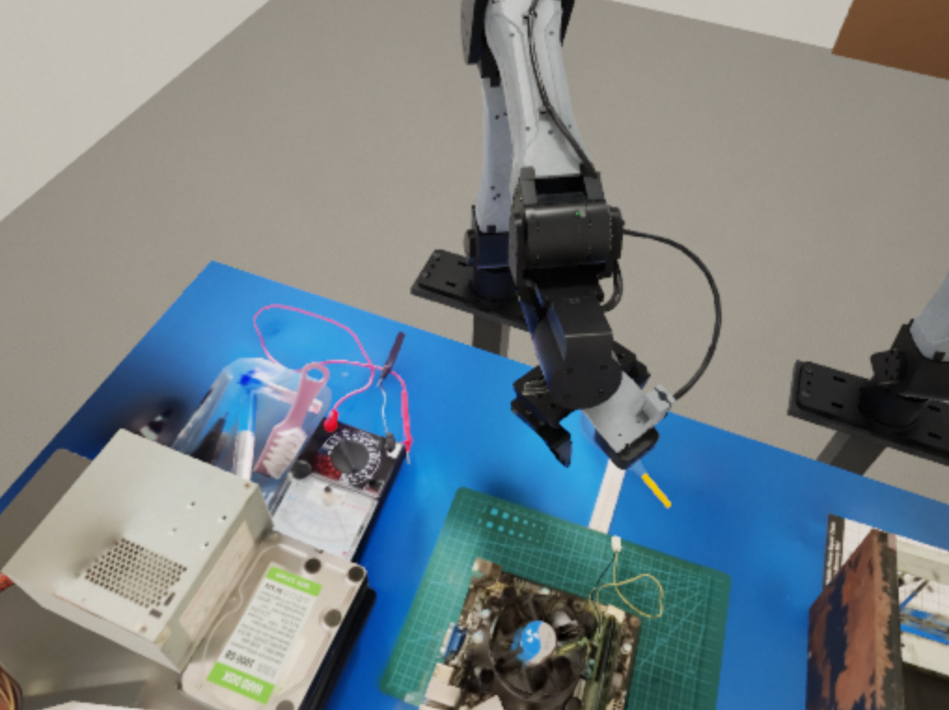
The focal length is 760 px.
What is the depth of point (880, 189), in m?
2.34
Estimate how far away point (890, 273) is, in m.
2.10
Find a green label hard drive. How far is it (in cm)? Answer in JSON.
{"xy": [280, 653], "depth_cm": 64.2}
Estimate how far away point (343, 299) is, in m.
1.95
